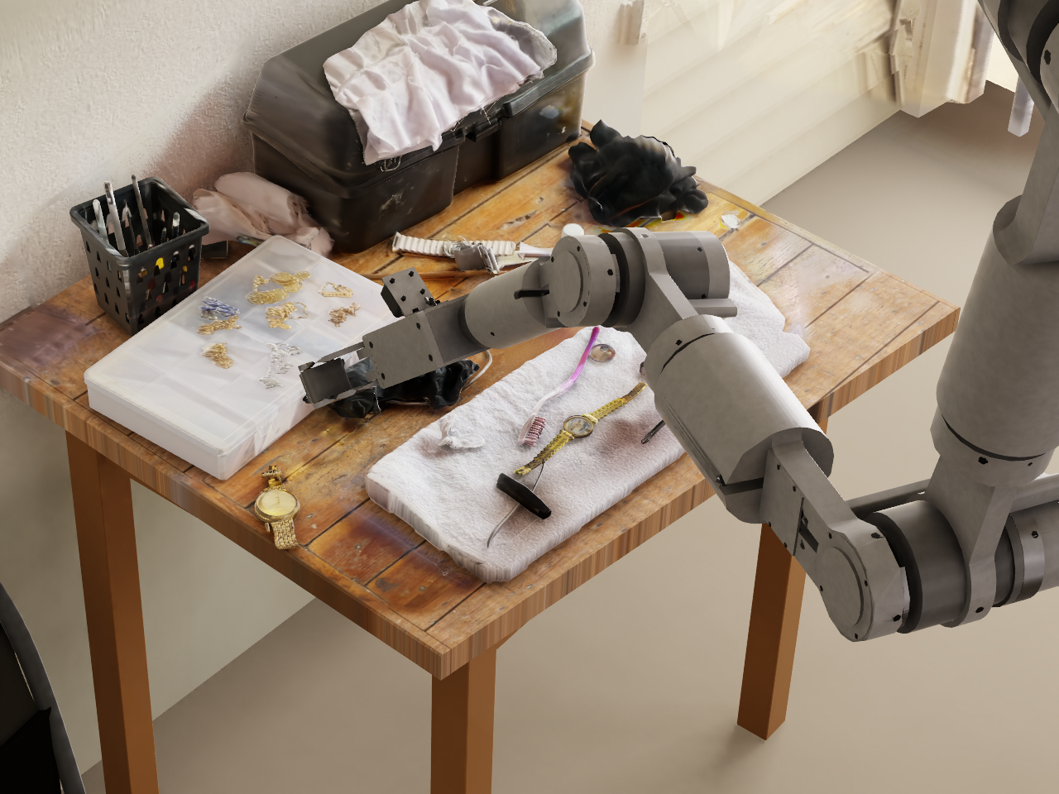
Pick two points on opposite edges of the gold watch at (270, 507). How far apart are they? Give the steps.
True span ≈ 4.2 cm
Edges: (254, 507), (300, 507)
Span in pixels = 300 - 254 = 46 px
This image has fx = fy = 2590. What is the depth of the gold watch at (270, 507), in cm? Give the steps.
Depth = focal length × true span / span in pixels = 2590 × 4.2 / 46 = 236.5 cm
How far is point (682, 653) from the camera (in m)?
3.270
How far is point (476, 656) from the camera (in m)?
2.337
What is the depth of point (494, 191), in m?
2.822
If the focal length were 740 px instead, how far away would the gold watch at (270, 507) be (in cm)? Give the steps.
Depth = focal length × true span / span in pixels = 740 × 4.2 / 46 = 67.6 cm
